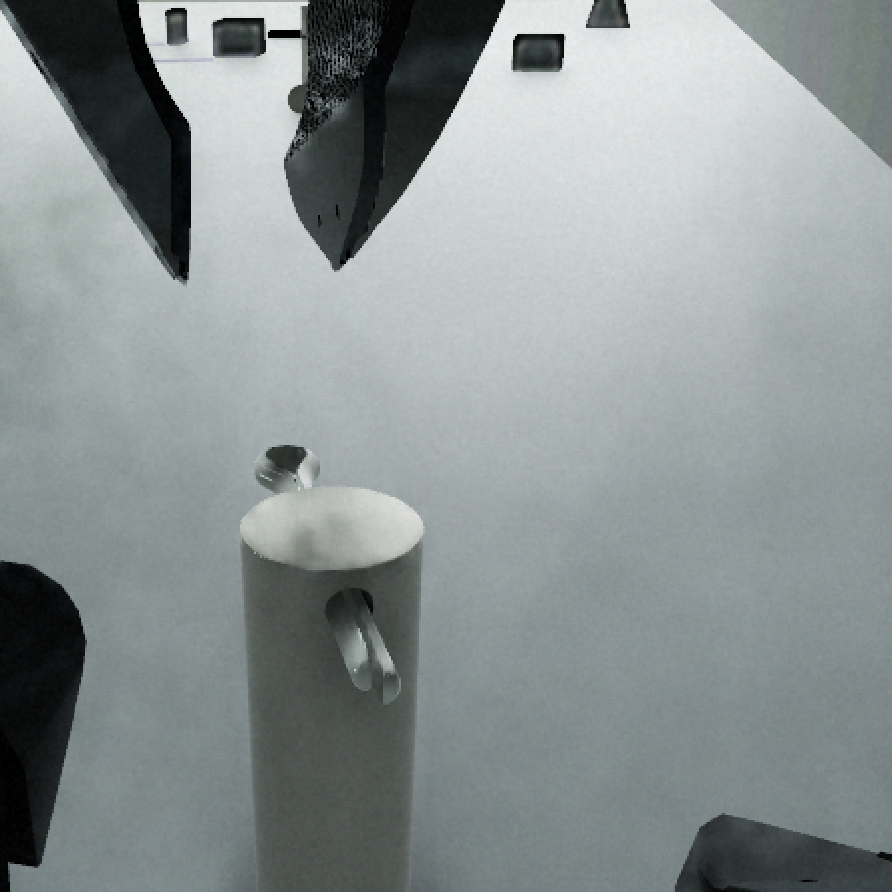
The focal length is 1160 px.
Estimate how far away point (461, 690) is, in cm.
20.8
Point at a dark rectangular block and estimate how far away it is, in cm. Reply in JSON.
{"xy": [545, 52], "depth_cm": 97.2}
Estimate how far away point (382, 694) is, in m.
0.109
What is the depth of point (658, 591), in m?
0.236
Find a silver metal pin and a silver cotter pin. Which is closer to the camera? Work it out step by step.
Silver metal pin: pixel (330, 843), depth ≈ 13.4 cm
Silver cotter pin: pixel (356, 642), depth ≈ 11.2 cm
Comparison: 11.2 < 13.4
Closer to the camera: silver cotter pin
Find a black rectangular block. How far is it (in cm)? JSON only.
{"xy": [247, 38], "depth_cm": 112.3}
